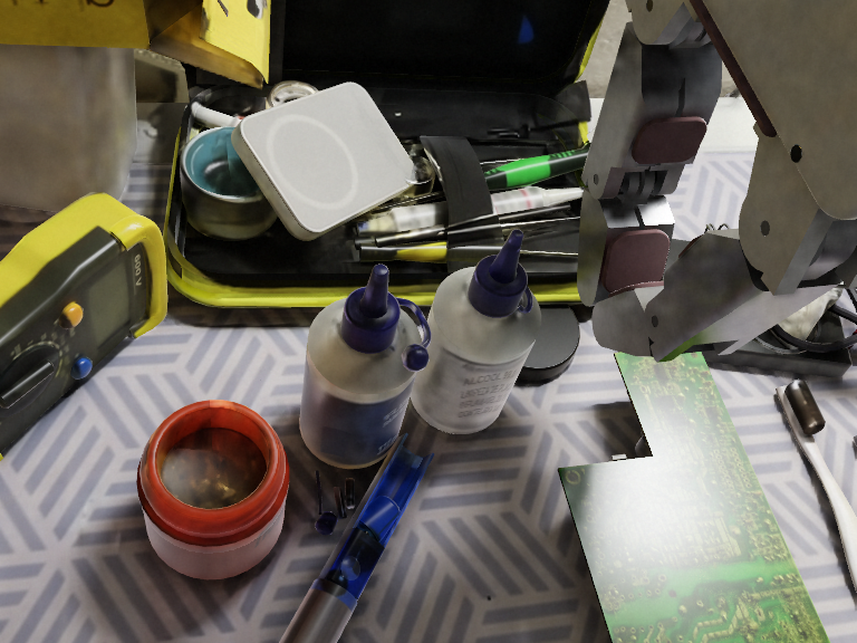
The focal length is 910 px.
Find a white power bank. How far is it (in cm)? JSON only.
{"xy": [343, 164], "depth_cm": 51.0}
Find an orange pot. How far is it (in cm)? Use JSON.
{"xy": [195, 493], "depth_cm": 39.0}
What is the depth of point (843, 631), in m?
0.451
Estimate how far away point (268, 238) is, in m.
0.522
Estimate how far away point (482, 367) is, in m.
0.416
